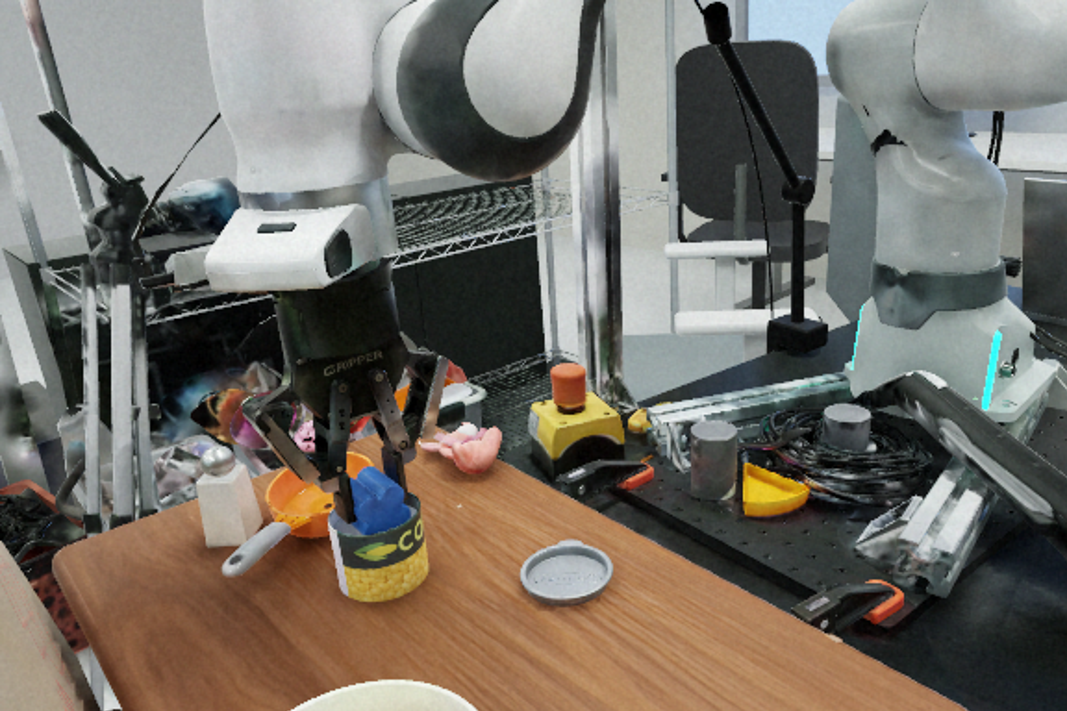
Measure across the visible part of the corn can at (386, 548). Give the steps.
Real size ≈ 6.2 cm
Edges: (335, 558), (425, 541)
Size in pixels = √((425 - 335)² + (558 - 541)²) = 92 px
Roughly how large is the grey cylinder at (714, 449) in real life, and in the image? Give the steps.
Real size ≈ 7.2 cm
Edges: (714, 420), (714, 499)
Size in pixels = 499 - 420 = 79 px
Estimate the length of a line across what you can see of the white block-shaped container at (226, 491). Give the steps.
Real size ≈ 8.3 cm
Edges: (218, 446), (237, 546)
Size in pixels = √((237 - 218)² + (546 - 446)²) = 102 px
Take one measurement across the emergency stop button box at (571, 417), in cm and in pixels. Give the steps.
Real size ≈ 8.9 cm
Edges: (530, 428), (611, 407)
Size in pixels = √((611 - 530)² + (428 - 407)²) = 84 px
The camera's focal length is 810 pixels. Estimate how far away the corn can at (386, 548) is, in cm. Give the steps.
Distance = focal length · real size / size in pixels = 810 · 6.2 / 92 = 54.6 cm
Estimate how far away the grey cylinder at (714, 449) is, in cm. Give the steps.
Distance = focal length · real size / size in pixels = 810 · 7.2 / 79 = 73.8 cm
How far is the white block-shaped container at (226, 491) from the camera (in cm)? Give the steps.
Distance = focal length · real size / size in pixels = 810 · 8.3 / 102 = 65.9 cm
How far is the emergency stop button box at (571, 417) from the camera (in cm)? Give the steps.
Distance = focal length · real size / size in pixels = 810 · 8.9 / 84 = 85.8 cm
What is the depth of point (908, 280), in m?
0.75
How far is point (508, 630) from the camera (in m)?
0.54
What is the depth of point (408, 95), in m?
0.41
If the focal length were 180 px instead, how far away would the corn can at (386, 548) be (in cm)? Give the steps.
Distance = focal length · real size / size in pixels = 180 · 6.2 / 92 = 12.1 cm
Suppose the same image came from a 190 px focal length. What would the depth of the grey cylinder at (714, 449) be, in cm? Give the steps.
Distance = focal length · real size / size in pixels = 190 · 7.2 / 79 = 17.3 cm
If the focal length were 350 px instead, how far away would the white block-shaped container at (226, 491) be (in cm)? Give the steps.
Distance = focal length · real size / size in pixels = 350 · 8.3 / 102 = 28.5 cm
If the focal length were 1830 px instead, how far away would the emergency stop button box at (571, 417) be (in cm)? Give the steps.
Distance = focal length · real size / size in pixels = 1830 · 8.9 / 84 = 193.9 cm
